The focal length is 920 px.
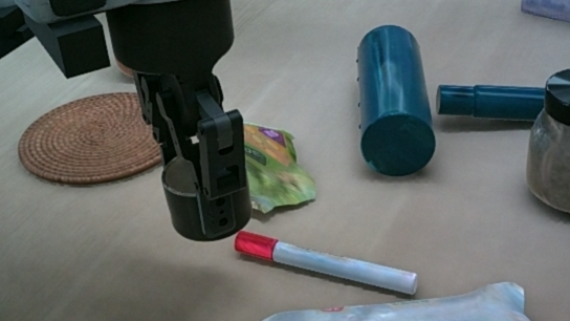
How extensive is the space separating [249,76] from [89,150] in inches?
7.89

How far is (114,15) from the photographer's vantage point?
531 mm

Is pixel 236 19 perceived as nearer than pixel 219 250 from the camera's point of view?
No

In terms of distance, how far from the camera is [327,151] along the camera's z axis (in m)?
0.825

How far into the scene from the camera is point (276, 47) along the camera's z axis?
1014 millimetres

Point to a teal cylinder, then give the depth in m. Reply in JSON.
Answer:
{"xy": [397, 82], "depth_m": 0.793}

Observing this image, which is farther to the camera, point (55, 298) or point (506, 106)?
point (506, 106)

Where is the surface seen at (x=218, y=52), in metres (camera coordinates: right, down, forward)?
(-0.039, -0.064, 0.547)

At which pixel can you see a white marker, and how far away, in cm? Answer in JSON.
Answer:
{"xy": [342, 269], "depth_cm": 66.7}

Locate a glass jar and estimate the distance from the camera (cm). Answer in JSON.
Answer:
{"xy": [566, 176], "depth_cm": 69.3}

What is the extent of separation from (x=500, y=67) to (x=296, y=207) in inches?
12.01

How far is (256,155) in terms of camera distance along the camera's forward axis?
77.4cm

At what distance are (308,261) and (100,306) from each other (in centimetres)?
15.6

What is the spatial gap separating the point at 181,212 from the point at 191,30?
5.47 inches

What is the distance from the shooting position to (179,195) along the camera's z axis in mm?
605

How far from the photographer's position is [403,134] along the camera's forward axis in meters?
0.759

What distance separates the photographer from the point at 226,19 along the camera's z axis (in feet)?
1.796

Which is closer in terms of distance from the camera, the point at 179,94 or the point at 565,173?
the point at 179,94

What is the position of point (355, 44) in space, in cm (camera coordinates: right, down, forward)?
(7.7, -12.6, 100.5)

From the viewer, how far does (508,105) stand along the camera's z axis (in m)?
0.821
